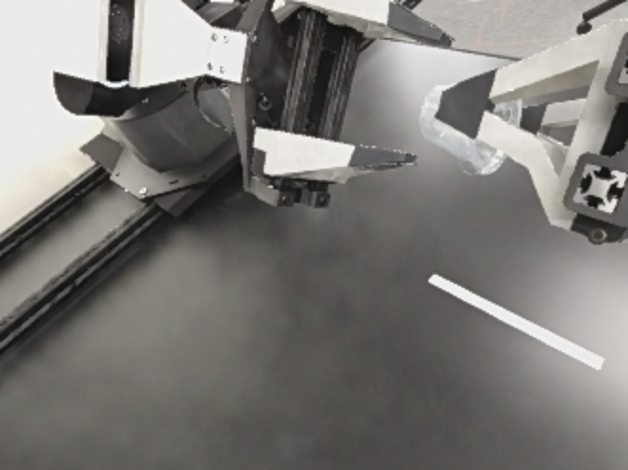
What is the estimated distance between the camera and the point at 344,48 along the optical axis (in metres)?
0.269

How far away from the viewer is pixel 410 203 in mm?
442

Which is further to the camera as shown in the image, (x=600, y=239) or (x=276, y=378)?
(x=276, y=378)

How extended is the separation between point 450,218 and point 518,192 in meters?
0.069

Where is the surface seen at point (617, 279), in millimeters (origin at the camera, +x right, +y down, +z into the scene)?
(234, 34, 306)

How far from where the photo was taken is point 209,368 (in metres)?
0.407

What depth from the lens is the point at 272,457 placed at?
33.0cm

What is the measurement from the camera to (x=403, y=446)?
11.63 inches

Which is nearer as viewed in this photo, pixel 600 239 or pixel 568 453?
pixel 600 239

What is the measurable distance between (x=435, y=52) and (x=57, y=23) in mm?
495

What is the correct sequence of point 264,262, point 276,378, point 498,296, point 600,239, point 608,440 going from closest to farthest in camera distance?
point 600,239 → point 608,440 → point 498,296 → point 276,378 → point 264,262

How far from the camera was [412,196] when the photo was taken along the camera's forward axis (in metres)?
0.448

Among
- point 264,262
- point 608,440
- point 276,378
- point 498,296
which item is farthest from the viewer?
point 264,262

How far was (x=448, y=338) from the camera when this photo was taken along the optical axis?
33.3cm

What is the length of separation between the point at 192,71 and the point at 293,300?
8.49 inches

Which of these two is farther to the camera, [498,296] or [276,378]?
[276,378]

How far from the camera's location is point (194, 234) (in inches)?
21.30

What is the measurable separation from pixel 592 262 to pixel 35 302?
21.52 inches

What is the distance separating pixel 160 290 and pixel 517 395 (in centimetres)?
36.7

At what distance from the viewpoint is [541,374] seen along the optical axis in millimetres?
286

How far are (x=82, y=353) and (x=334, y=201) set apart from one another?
0.290 meters

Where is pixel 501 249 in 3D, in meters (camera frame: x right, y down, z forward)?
(0.165, 0.013, 0.365)

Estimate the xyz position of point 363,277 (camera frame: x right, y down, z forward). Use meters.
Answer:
(0.049, 0.040, 0.405)
